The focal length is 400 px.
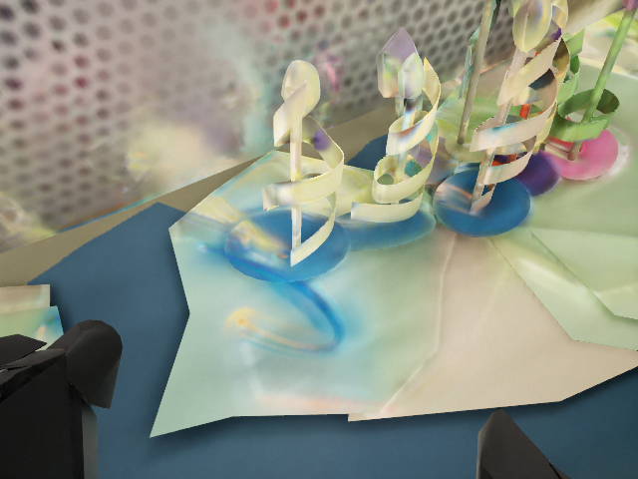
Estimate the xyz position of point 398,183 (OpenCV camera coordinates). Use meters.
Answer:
(0.042, -0.030, 0.212)

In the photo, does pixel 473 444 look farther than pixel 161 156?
No

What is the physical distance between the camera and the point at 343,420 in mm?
175

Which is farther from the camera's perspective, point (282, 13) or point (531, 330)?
point (282, 13)

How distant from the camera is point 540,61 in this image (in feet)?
0.495

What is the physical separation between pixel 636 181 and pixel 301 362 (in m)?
0.215

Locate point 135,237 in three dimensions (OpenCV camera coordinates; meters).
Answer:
(-0.117, -0.002, 0.251)

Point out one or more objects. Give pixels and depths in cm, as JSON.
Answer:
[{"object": "paper ornament", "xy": [606, 148], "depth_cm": 24.0}, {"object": "paper tree", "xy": [468, 209], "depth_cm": 22.4}]

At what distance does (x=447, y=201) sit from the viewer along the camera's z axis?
9.02 inches

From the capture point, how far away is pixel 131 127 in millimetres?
233

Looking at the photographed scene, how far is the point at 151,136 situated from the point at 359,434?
201 mm

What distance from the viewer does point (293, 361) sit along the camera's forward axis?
185 millimetres

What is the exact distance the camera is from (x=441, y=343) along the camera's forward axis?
0.185m

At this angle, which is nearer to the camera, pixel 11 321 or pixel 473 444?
pixel 473 444

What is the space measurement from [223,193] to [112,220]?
78mm

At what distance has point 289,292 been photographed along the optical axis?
0.681 feet

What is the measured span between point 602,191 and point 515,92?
10.9cm

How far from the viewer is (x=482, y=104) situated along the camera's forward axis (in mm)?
282
